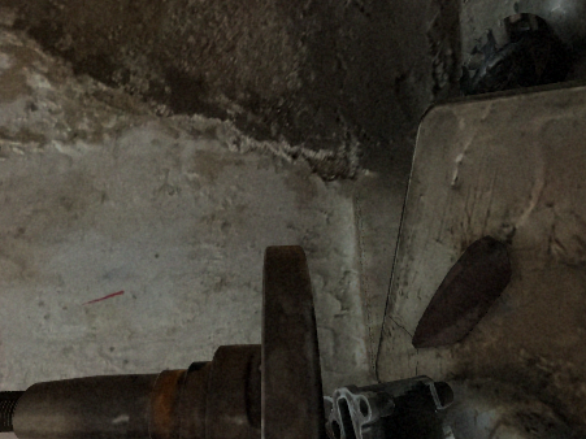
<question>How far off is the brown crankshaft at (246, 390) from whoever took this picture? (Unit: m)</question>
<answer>0.095</answer>
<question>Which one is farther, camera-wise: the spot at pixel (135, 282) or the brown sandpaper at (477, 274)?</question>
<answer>spot at pixel (135, 282)</answer>
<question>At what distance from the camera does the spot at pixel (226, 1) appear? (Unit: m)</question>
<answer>0.410</answer>
